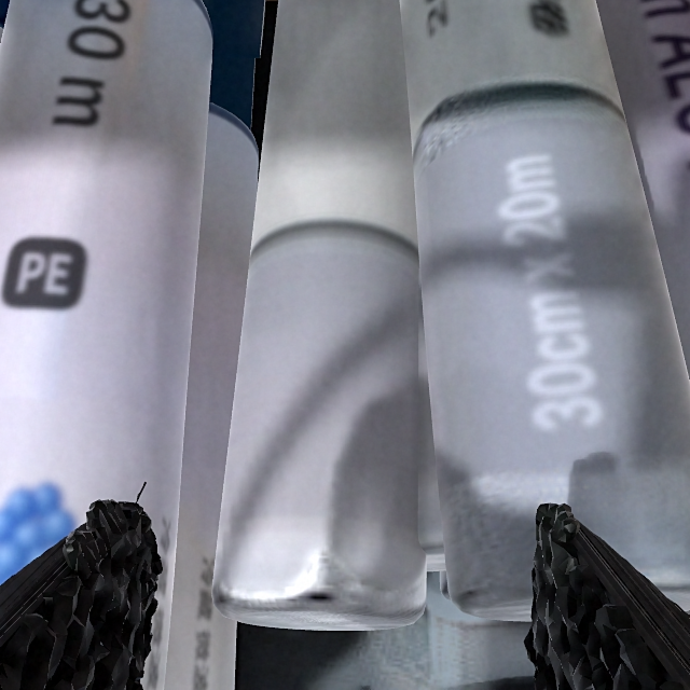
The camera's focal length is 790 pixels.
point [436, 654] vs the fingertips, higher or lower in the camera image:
lower
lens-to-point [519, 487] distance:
11.6 centimeters
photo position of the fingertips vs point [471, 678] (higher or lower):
higher
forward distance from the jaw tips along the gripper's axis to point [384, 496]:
5.0 centimeters
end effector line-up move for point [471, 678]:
right: 3.6 centimeters, down: 13.3 centimeters
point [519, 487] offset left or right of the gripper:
right: 2.6 centimeters
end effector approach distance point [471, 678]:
8.0 centimeters
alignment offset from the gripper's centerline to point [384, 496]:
right: 0.7 centimeters, down: 3.6 centimeters
